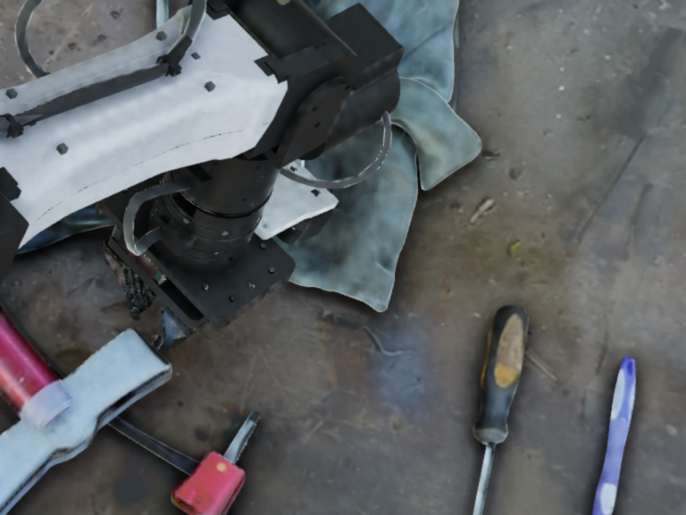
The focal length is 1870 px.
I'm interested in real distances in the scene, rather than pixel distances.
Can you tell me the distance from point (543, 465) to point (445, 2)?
12.07 inches

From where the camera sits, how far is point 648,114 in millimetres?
1245

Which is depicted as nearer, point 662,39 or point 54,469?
point 54,469

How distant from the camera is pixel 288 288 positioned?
117.2 centimetres

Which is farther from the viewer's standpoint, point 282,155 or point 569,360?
point 569,360

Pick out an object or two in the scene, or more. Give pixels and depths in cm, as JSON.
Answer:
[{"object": "purple toothbrush", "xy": [615, 453], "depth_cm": 113.6}, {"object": "red hand pump", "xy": [36, 398], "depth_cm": 108.5}]

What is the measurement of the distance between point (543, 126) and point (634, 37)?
0.316 ft

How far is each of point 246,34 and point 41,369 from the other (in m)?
0.305

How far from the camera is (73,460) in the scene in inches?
43.91

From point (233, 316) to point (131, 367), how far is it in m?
0.103

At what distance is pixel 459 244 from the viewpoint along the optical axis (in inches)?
47.04

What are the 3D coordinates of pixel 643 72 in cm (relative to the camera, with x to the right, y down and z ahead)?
(20.2, -12.4, 125.8)

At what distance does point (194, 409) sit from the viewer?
44.68 inches

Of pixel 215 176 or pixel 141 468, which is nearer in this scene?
pixel 215 176

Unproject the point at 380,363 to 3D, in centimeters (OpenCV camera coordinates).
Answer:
(2.3, 6.6, 115.8)

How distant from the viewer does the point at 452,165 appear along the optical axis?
1.189m

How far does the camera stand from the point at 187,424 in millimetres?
1131

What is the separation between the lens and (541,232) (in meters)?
1.204
